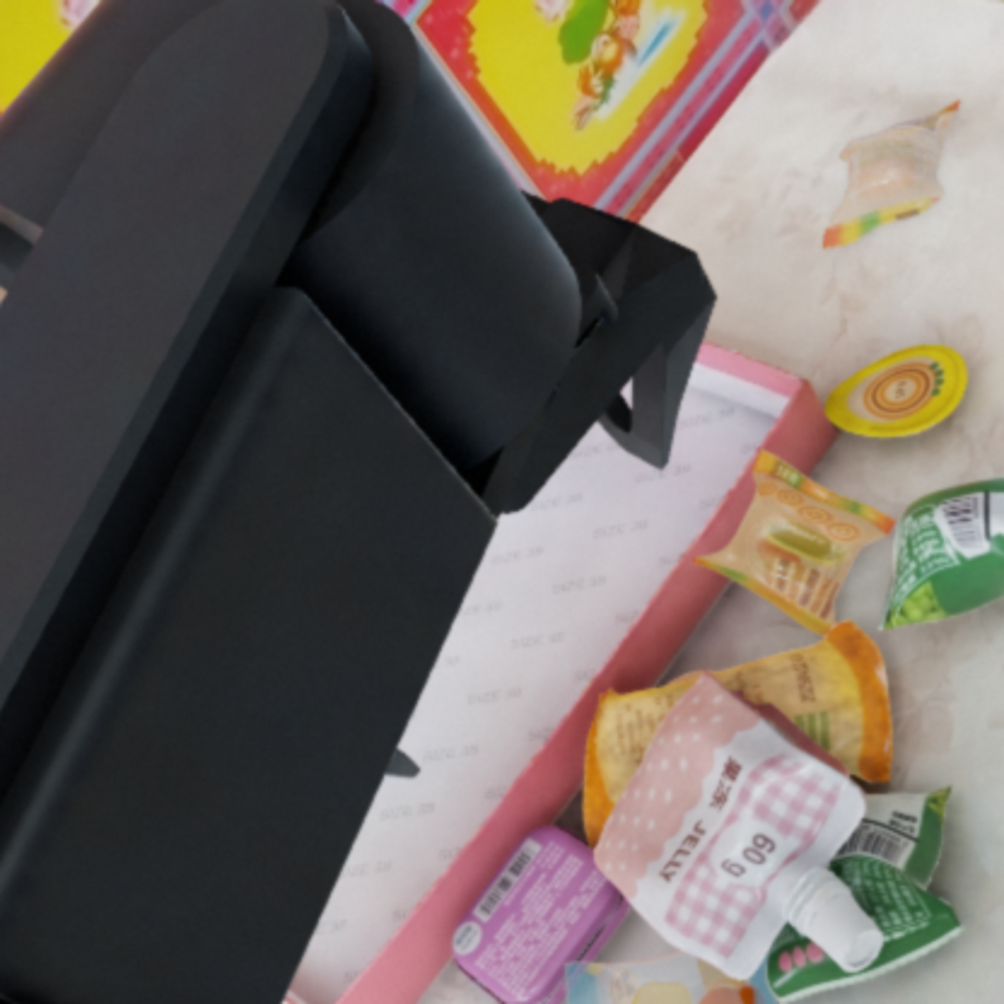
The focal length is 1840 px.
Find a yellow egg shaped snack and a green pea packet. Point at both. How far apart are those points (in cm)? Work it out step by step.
Yellow egg shaped snack: at (870, 404), depth ≈ 65.4 cm
Green pea packet: at (935, 544), depth ≈ 57.7 cm
Gap across the image ≈ 4.9 cm
Depth gap = 65.4 − 57.7 = 7.7 cm
Straight-line distance = √(gap across the image² + depth gap²) = √(4.9² + 7.7²) = 9.1 cm
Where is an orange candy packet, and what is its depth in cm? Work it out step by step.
Location: (802, 536)
Edge pixels: (762, 598), (824, 487)
Apparent size = √((824 − 762)² + (598 − 487)²) = 127 px
Actual size ≈ 4.6 cm
Distance = focal length × actual size ÷ apparent size = 1840 × 4.6 ÷ 127 = 66.6 cm
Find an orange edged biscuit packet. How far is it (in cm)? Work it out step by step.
Location: (853, 720)
Edge pixels: (800, 728), (866, 634)
Apparent size = √((866 − 800)² + (728 − 634)²) = 115 px
Actual size ≈ 3.7 cm
Distance = focal length × actual size ÷ apparent size = 1840 × 3.7 ÷ 115 = 59.2 cm
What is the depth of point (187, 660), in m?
0.241
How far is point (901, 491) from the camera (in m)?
0.643
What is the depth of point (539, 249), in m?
0.294
